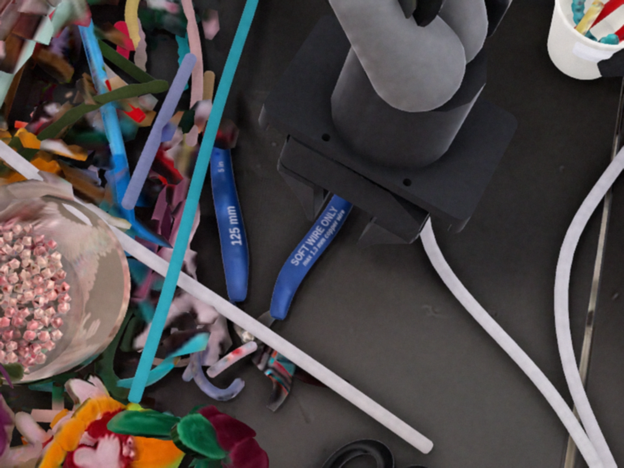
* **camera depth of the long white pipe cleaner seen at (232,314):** 67.6 cm
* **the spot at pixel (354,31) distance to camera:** 50.7 cm
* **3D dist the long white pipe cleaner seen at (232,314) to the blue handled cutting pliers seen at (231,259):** 3.4 cm
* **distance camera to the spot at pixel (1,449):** 58.3 cm
